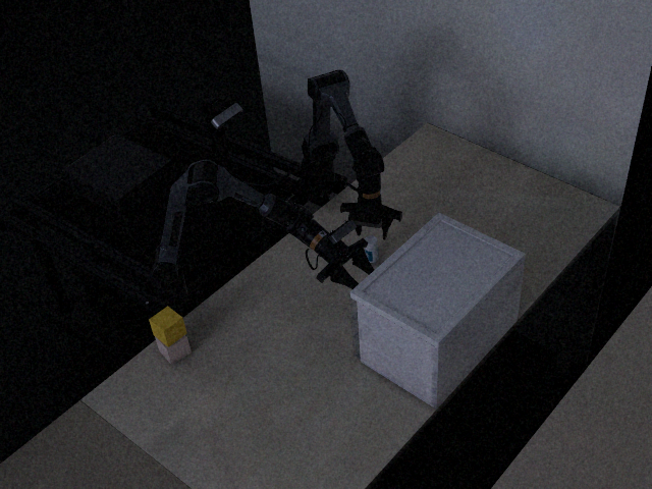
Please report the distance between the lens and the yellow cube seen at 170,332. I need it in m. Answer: 2.08
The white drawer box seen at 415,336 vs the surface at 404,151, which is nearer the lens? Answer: white drawer box seen at 415,336
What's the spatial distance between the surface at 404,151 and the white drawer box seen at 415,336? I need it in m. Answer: 0.98
